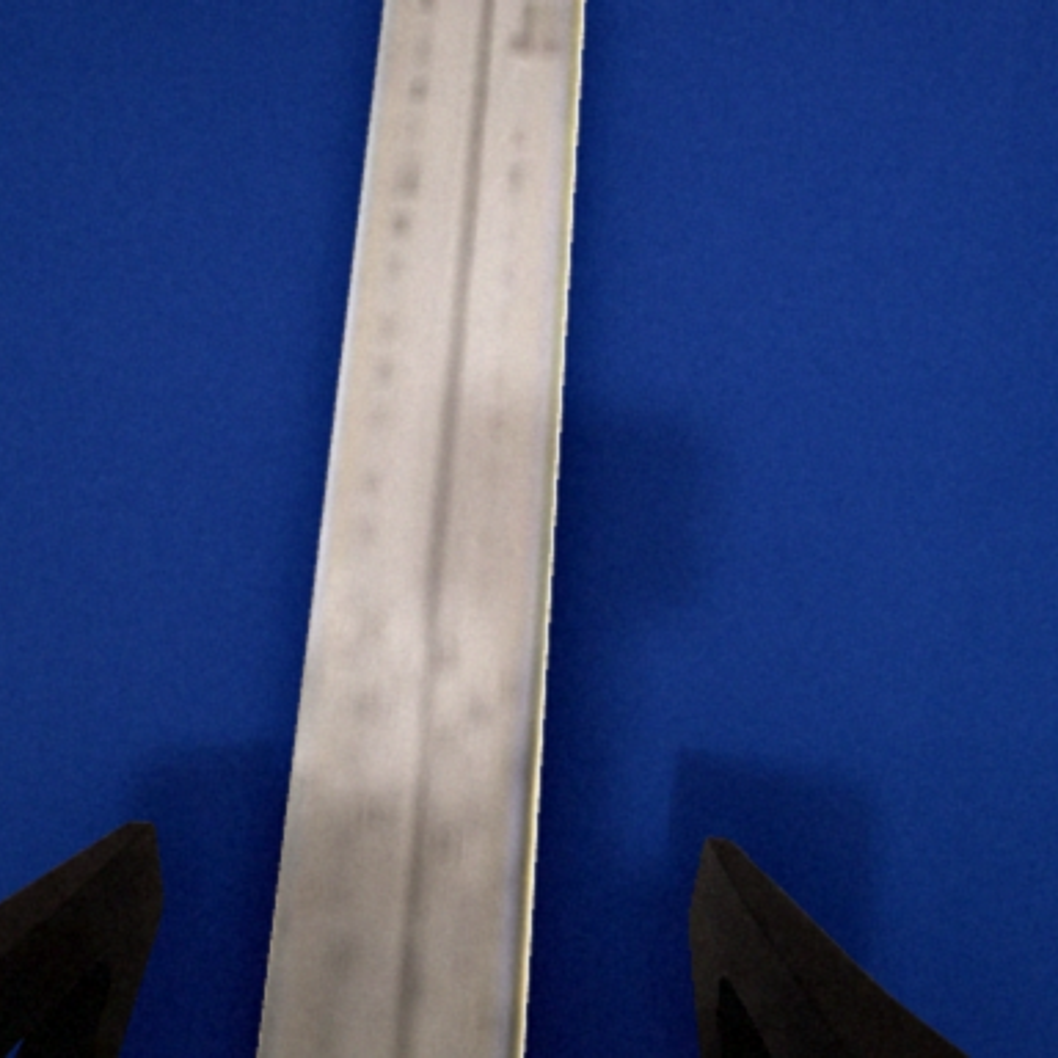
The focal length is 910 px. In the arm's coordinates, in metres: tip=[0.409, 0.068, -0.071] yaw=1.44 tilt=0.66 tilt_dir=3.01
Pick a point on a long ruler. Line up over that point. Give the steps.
Long ruler: pixel (433, 378)
Spot straight below the gripper: (439, 845)
Offset right in the image ~ -0.007 m
Offset up in the image ~ 0.074 m
Image right, in the arm's axes = (cos(yaw), sin(yaw)) = (cos(1.44), sin(1.44)) = (0.130, 0.991)
Image up, in the arm's axes = (-sin(yaw), cos(yaw)) = (-0.991, 0.130)
Move = offset right * image right + offset up * image up = -0.007 * (0.130, 0.991) + 0.074 * (-0.991, 0.130) = (-0.074, 0.003) m
New position = tip + move = (0.409, 0.068) + (-0.074, 0.003) = (0.335, 0.071) m
Length of the move = sqrt((-0.074)**2 + 0.003**2) = 0.074 m
Already lined up (within 0.02 m)? 0.074 >= 0.02, so no
